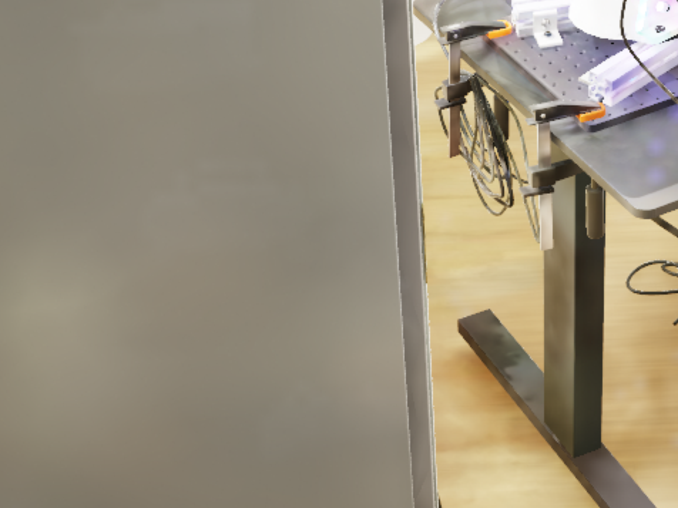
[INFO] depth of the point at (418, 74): 408 cm
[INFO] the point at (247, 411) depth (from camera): 217 cm
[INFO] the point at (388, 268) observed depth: 208 cm
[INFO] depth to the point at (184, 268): 204 cm
